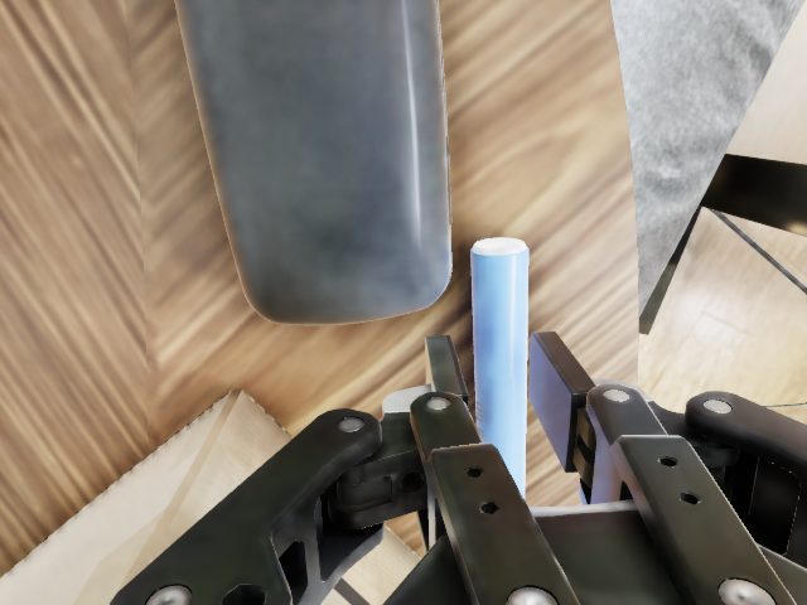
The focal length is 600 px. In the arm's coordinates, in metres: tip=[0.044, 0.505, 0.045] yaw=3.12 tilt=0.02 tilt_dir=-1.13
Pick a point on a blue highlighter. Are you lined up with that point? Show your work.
Blue highlighter: pixel (503, 405)
Going straight down, the gripper lands at: (476, 338)
Offset right in the image: about 0.007 m
Offset up in the image: about -0.022 m
Image right, in the arm's axes = (cos(yaw), sin(yaw)) = (cos(3.12), sin(3.12)) = (-1.000, 0.022)
Image up, in the arm's axes = (-sin(yaw), cos(yaw)) = (-0.022, -1.000)
Move = offset right * image right + offset up * image up = 0.007 * (-1.000, 0.022) + (-0.022) * (-0.022, -1.000) = (-0.007, 0.022) m
Goal = tip + move = (0.044, 0.505) + (-0.007, 0.022) = (0.037, 0.527) m
Length of the move = sqrt((-0.007)^2 + 0.022^2) = 0.023 m
Lined up (within 0.02 m)? 0.023 >= 0.02, so no
